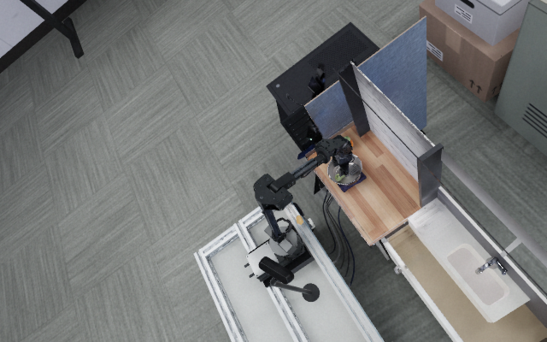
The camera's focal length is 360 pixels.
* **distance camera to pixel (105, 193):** 2.42 meters.
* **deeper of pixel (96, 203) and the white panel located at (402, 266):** Pixel (96, 203).
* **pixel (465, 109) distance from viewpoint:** 1.73 meters.
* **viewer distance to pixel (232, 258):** 1.38 meters.
